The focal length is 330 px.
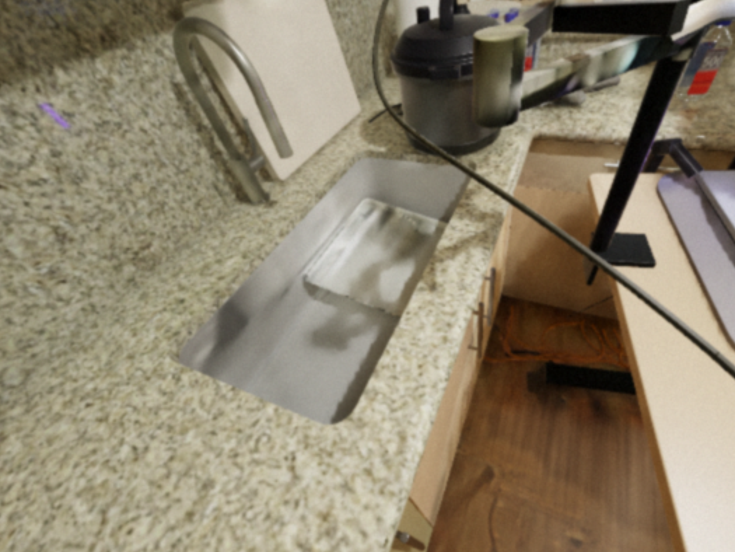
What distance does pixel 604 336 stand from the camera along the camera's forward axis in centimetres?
121.7

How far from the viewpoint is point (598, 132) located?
0.743m

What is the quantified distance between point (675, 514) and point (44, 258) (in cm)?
89.3

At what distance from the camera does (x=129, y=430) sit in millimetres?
500

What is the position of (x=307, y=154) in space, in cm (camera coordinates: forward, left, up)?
(93.1, 14.2, 32.8)

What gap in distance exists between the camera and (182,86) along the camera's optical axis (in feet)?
2.331

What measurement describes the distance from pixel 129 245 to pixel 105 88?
26.1 centimetres

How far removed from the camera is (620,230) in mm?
515

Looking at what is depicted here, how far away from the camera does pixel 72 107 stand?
23.21 inches

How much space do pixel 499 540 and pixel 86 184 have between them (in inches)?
51.12

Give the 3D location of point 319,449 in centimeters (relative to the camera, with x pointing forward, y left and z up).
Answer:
(41.0, 4.8, -20.9)

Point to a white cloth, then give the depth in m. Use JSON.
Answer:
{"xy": [704, 13], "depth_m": 0.233}

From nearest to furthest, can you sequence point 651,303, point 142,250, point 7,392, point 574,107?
point 651,303, point 7,392, point 142,250, point 574,107

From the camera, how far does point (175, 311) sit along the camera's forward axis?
2.107 feet

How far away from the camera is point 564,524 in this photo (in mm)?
889

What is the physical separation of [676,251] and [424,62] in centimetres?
58.5

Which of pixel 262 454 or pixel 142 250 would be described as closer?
pixel 262 454

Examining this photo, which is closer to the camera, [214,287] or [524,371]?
[214,287]
